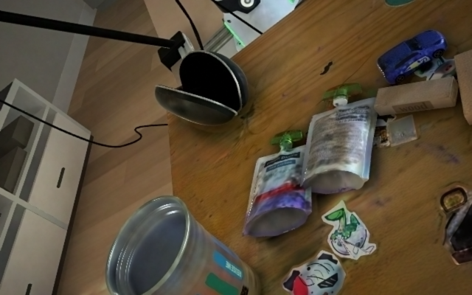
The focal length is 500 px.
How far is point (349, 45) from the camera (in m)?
0.607
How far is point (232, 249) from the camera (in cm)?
53.9
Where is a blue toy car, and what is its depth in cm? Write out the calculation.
Position in the image: (391, 66)
Endpoints: (382, 74), (442, 35)
Size in pixels = √((442 - 382)² + (74 - 35)²) = 72 px
Physical size ≈ 6.9 cm
Depth = focal length · physical size / size in pixels = 500 · 6.9 / 72 = 47.9 cm
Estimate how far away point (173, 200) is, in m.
0.442
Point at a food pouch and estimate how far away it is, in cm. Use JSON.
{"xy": [271, 192], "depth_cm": 51.2}
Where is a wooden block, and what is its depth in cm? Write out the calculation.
Position in the image: (413, 101)
Endpoints: (374, 104), (457, 90)
Size in pixels = √((457 - 374)² + (104 - 90)²) = 84 px
Physical size ≈ 7.8 cm
Depth = focal length · physical size / size in pixels = 500 · 7.8 / 84 = 46.4 cm
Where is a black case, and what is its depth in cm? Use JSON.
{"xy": [203, 82], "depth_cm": 76.8}
